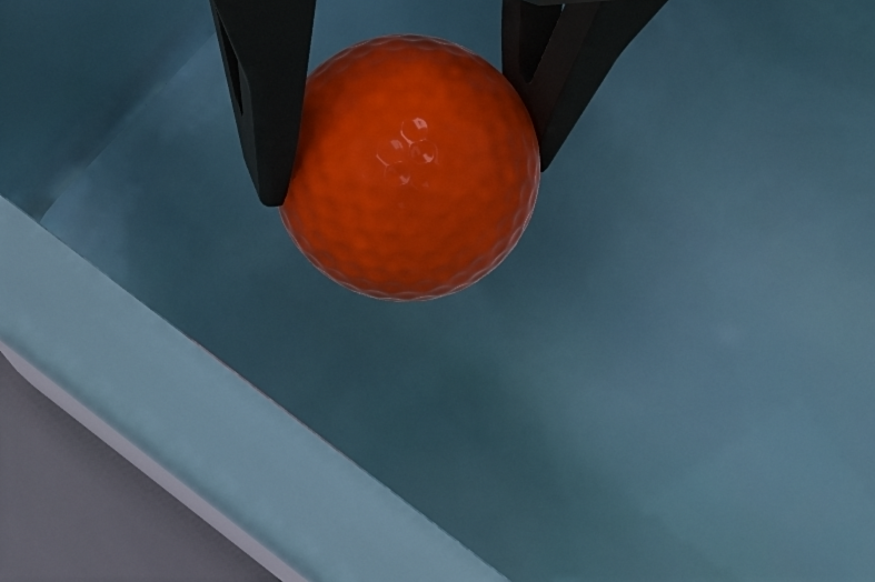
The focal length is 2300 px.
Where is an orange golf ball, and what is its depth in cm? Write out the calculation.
Position in the image: (370, 207)
Edges: (385, 300), (443, 38)
Span in pixels = sqrt((443 - 385)^2 + (300 - 38)^2) = 268 px
True span ≈ 4.2 cm
Depth = focal length * true span / span in pixels = 2300 * 4.2 / 268 = 36.0 cm
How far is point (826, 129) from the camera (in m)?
0.50
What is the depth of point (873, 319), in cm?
48.0
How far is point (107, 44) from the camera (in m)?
0.48
